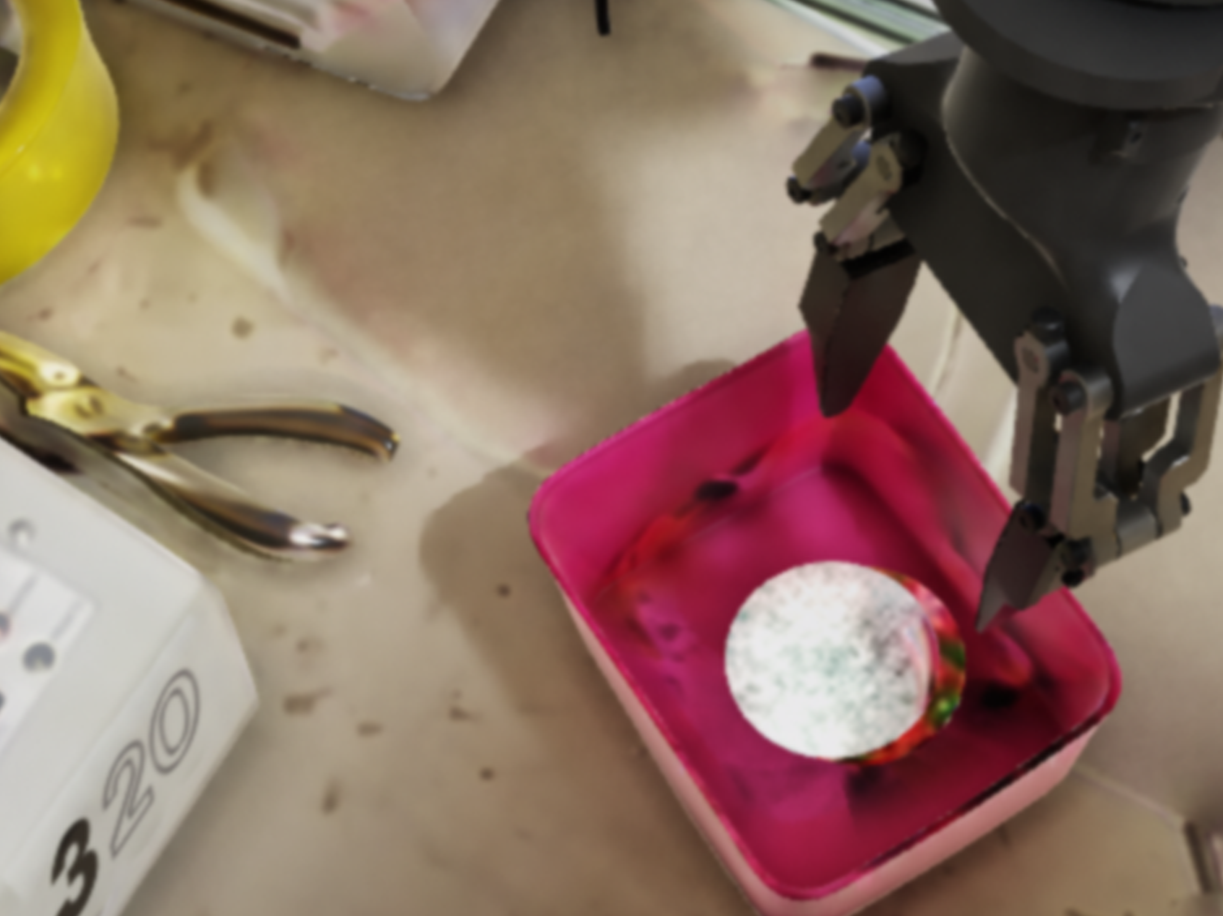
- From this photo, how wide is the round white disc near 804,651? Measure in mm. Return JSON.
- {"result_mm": 53}
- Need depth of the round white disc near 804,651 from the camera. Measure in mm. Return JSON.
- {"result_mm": 707}
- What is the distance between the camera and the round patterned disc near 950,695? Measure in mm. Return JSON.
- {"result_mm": 705}
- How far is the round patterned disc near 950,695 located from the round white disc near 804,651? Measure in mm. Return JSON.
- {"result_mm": 38}
